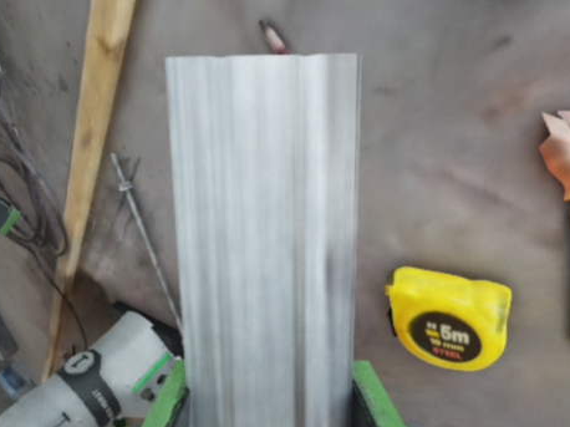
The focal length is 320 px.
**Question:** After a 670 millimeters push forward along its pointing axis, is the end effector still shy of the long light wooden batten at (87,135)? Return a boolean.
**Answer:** false

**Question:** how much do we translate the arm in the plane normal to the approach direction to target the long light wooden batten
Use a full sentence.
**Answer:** The in-plane displacement between the gripper axis and the long light wooden batten amounts to 213 millimeters to the left and 135 millimeters up.

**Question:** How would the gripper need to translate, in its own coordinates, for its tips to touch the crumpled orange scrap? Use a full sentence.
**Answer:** Getting the fingertips onto the crumpled orange scrap requires moving 153 millimeters to the right, 80 millimeters up and 70 millimeters forward.

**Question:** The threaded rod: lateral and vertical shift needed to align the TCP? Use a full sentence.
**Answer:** Centering the claw on the threaded rod means moving it 178 millimeters to the left and 73 millimeters up.

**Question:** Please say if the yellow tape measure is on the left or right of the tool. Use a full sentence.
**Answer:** Compared with the jaws, the yellow tape measure is off to the right.

